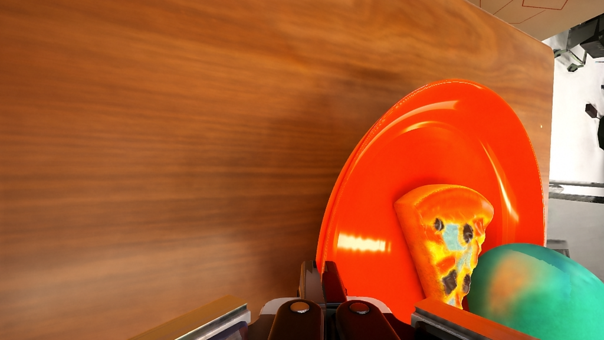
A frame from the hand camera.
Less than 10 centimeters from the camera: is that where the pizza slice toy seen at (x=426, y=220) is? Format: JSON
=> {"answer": false}
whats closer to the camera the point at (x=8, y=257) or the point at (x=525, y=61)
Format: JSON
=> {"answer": "point at (x=8, y=257)"}
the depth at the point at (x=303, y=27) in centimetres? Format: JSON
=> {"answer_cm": 16}
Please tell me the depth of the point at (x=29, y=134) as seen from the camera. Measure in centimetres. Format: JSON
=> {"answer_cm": 10}
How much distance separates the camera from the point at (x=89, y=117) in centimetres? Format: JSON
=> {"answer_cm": 11}
